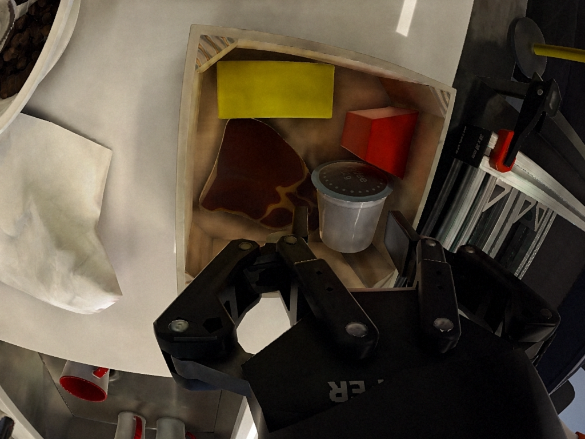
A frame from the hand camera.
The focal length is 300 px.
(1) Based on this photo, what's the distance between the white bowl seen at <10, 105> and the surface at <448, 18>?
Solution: 0.280 meters.
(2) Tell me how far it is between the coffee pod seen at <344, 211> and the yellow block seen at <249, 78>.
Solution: 0.088 meters.
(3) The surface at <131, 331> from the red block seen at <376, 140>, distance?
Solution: 0.255 meters.
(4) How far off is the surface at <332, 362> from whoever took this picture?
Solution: 0.069 meters.
